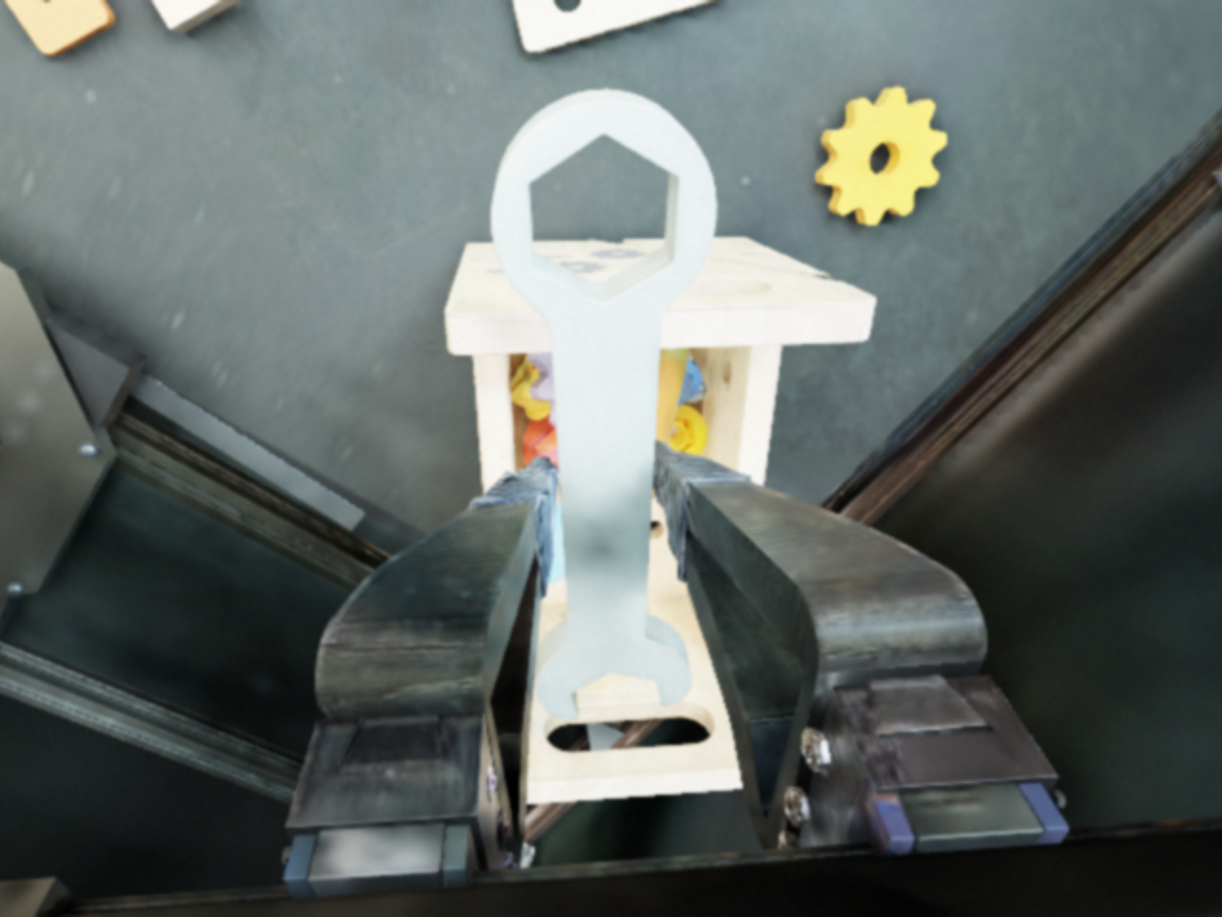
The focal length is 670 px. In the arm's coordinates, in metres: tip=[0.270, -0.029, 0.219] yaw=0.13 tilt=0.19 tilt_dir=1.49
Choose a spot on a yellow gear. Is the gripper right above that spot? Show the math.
Yellow gear: pixel (877, 119)
Spot straight below the gripper: (562, 318)
Offset right in the image ≈ 0.140 m
Offset up in the image ≈ 0.067 m
Image right, in the arm's axes = (cos(yaw), sin(yaw)) = (cos(0.13), sin(0.13)) = (0.992, 0.130)
Image up, in the arm's axes = (-sin(yaw), cos(yaw)) = (-0.130, 0.992)
Move = offset right · image right + offset up · image up = 0.140 · (0.992, 0.130) + 0.067 · (-0.130, 0.992) = (0.130, 0.085) m
Goal = tip + move = (0.270, -0.029) + (0.130, 0.085) = (0.400, 0.056) m
Length of the move = √(0.130² + 0.085²) = 0.155 m
Lined up (within 0.02 m)? 0.155 ≥ 0.02, so no
